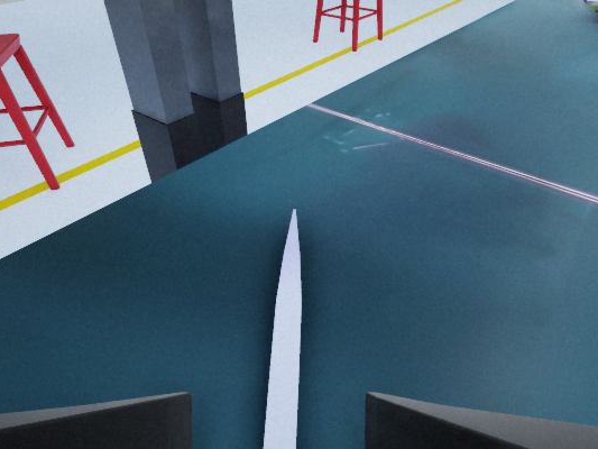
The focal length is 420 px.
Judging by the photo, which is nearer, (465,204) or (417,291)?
(417,291)

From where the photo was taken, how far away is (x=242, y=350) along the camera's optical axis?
0.134 meters

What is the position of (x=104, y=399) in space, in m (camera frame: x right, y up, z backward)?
(-0.055, -0.050, -0.122)

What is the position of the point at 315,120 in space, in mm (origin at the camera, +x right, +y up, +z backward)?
(11, 64, -262)

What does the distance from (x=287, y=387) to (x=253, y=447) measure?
1.7 centimetres

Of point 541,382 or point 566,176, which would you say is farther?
point 566,176

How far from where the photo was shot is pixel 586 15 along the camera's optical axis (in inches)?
18.21

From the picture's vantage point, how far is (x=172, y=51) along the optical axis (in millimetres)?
531

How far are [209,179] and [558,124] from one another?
0.211 meters

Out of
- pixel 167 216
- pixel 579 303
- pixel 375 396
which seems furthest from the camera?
pixel 167 216

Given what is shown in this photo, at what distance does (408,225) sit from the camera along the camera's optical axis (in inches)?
7.13

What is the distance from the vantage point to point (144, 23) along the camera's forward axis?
489 millimetres

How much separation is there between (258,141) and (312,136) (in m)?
0.031

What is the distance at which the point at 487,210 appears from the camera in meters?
0.188

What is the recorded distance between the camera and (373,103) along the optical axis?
281 millimetres

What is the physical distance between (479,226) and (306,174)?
0.280 ft

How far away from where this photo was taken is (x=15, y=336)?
140mm
